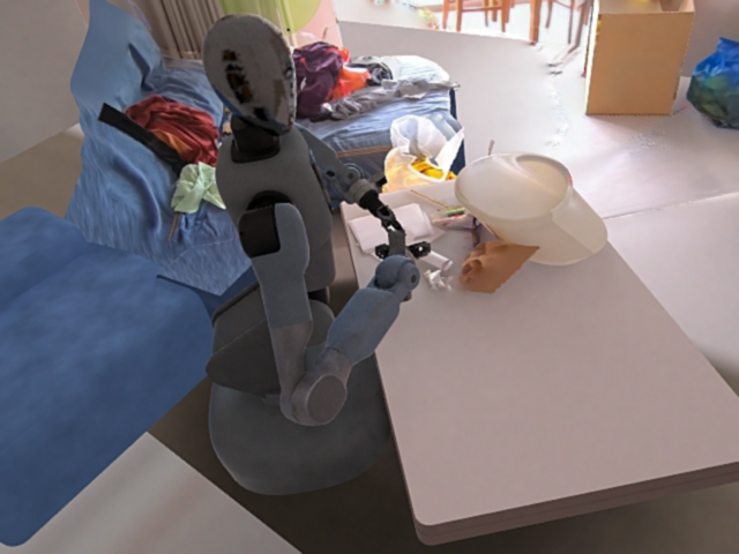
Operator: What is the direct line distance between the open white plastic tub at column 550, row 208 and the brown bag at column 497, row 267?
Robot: 33 cm.
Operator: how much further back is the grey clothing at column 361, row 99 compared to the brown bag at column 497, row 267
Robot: 108 cm.
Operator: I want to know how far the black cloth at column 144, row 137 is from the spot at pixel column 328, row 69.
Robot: 94 cm.
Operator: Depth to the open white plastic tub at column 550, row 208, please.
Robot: 178 cm.
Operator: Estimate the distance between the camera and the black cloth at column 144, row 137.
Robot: 239 cm.
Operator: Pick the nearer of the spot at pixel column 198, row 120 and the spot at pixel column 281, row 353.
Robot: The spot at pixel column 281, row 353.
